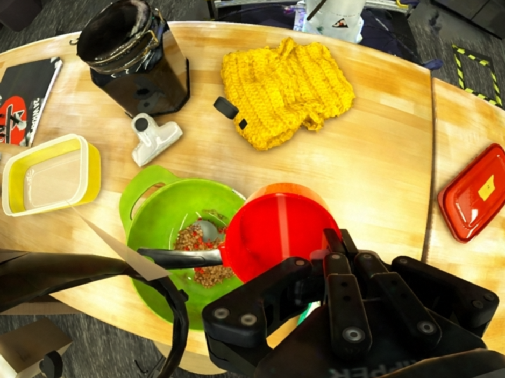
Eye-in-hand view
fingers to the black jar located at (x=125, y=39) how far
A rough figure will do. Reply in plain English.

It's 31 cm.

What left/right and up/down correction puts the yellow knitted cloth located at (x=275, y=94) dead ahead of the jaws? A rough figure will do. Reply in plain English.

Approximately 5 cm to the left and 12 cm up.

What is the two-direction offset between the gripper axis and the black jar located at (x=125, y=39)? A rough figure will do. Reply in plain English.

The alignment correction needed for the black jar located at (x=125, y=39) in the gripper frame is 21 cm to the left and 19 cm up.

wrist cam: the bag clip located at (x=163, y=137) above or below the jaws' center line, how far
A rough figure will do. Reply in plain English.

Jog 6 cm up.

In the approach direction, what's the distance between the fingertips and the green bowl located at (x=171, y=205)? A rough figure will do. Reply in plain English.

Still 17 cm.

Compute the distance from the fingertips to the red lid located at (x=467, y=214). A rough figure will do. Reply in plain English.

I estimate 37 cm.

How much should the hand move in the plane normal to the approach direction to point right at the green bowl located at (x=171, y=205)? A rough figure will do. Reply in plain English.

The sideways and vertical offset from the gripper's axis to the green bowl located at (x=171, y=205) is 19 cm to the left and 3 cm down.

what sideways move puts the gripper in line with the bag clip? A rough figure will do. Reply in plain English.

22 cm to the left, more or less.

